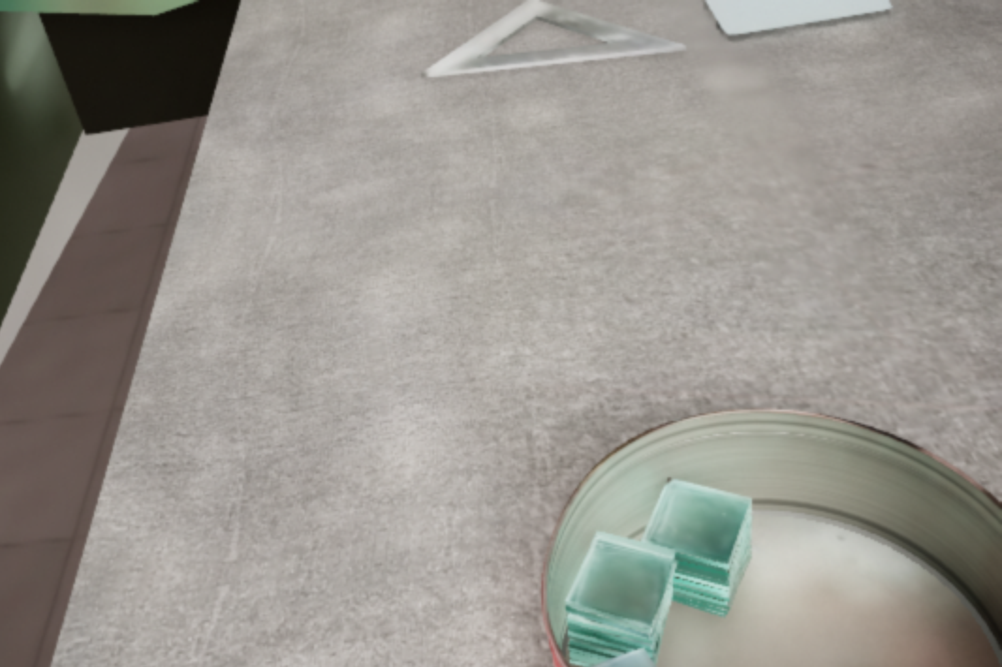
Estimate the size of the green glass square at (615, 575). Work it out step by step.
Physical size ≈ 4.4 cm
Edges: (581, 565), (663, 589)
Apparent size = sqrt((663 - 581)^2 + (589 - 565)^2) = 85 px
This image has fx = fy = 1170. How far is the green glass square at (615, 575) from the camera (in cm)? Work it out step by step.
Distance = focal length * physical size / apparent size = 1170 * 4.4 / 85 = 60.6 cm
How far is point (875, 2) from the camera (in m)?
1.12
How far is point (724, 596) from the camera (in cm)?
61.3
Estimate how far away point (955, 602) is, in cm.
60.6
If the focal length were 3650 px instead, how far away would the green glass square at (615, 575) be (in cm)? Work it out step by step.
Distance = focal length * physical size / apparent size = 3650 * 4.4 / 85 = 188.9 cm
